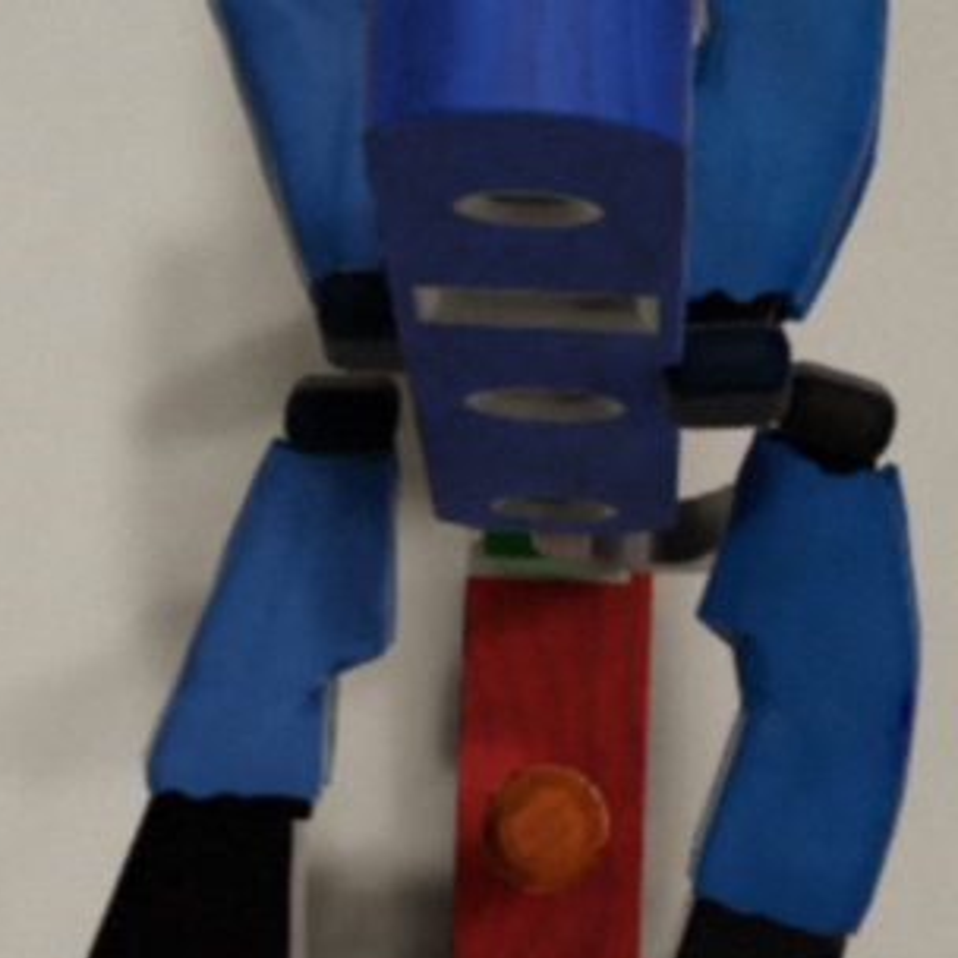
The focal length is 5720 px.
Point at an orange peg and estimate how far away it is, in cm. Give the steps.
Pixel: (534, 836)
Opposite edges: (479, 828), (608, 828)
Apparent size = 608 - 479 = 129 px
Actual size ≈ 1.5 cm
Depth = focal length × actual size / apparent size = 5720 × 1.5 / 129 = 66.5 cm
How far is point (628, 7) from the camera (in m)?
0.409
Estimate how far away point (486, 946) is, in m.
0.734
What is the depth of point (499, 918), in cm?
73.4
